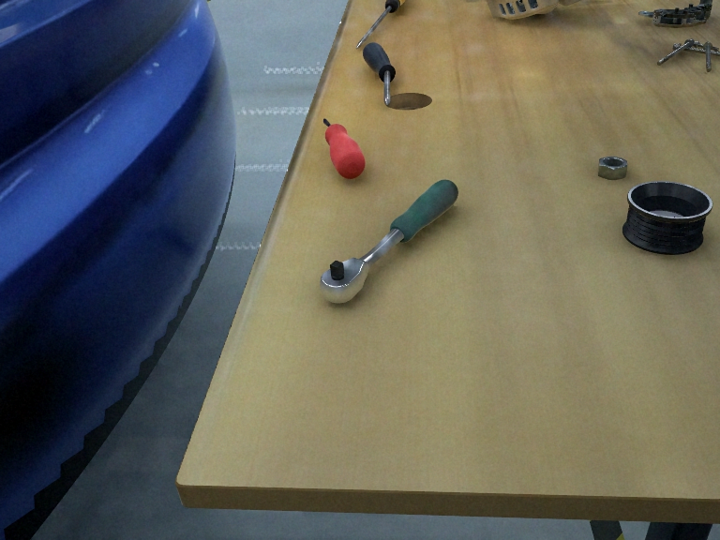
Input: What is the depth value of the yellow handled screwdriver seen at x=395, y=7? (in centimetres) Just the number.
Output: 104.0
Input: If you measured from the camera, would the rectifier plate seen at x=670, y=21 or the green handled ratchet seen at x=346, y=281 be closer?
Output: green handled ratchet
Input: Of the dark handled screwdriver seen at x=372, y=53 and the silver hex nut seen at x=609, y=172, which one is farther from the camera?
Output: dark handled screwdriver
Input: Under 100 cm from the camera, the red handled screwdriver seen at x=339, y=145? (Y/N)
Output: Y
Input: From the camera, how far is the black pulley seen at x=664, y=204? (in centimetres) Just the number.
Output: 50.6
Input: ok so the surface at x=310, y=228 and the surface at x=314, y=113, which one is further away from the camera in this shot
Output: surface at x=314, y=113
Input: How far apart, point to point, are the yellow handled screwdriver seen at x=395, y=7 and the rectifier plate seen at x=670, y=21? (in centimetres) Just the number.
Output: 38.5
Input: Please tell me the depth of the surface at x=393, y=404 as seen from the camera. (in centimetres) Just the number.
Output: 37.9
